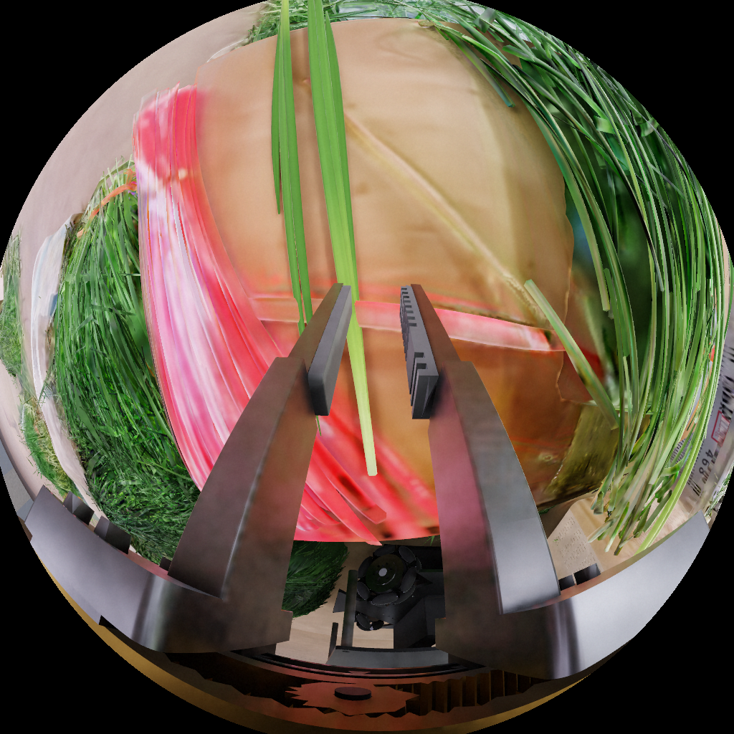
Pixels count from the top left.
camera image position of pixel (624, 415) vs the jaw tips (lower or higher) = lower
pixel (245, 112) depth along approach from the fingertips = 58 mm
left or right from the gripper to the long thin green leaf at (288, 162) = left
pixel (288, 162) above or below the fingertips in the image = above
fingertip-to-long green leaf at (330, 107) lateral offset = 24 mm to the left
